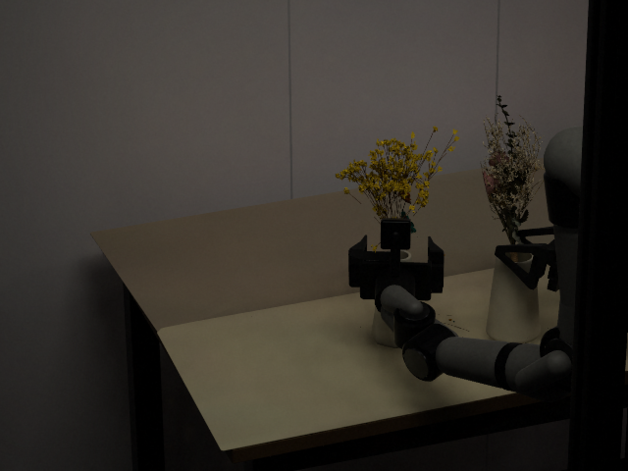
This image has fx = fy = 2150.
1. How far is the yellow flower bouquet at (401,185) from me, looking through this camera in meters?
3.11 meters
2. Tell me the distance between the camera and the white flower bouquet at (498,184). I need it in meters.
3.18 meters
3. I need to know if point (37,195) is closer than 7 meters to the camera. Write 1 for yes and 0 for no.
1
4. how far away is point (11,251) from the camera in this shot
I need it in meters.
3.62 meters
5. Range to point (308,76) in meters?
3.68 meters
